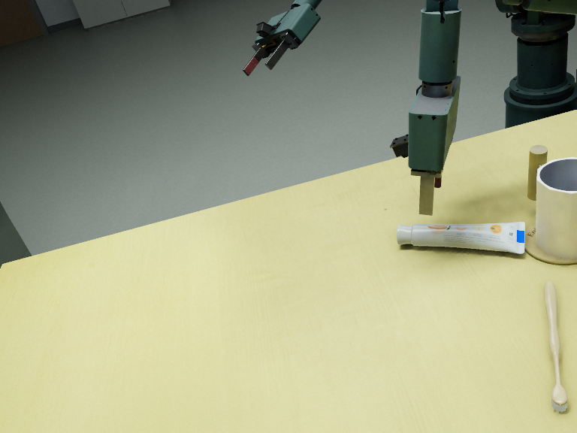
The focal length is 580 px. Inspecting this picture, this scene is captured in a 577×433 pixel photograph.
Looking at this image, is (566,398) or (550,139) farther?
(550,139)

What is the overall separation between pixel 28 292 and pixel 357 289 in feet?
1.87

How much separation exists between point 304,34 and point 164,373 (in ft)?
2.49

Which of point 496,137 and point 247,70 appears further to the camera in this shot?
point 247,70

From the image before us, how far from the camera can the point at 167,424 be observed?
2.279 feet

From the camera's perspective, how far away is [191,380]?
0.74 meters

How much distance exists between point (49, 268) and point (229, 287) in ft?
1.23

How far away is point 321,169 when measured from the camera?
2.60 metres

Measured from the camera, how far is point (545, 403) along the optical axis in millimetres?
606

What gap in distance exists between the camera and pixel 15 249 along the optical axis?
5.811ft

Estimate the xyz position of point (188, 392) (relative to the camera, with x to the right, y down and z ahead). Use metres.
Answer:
(-0.125, 0.221, 0.727)

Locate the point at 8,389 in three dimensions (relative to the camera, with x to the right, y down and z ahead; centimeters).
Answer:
(-38.9, 24.1, 80.6)

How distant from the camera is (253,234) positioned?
978 mm

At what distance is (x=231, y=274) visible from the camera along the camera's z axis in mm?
904

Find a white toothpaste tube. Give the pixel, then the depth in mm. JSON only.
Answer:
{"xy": [484, 239], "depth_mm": 798}

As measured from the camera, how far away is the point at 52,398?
77.3 centimetres

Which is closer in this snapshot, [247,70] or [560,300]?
[560,300]

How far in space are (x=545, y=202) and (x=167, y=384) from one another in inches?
21.13

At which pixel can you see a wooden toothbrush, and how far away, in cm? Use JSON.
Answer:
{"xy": [554, 343], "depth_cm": 64.7}
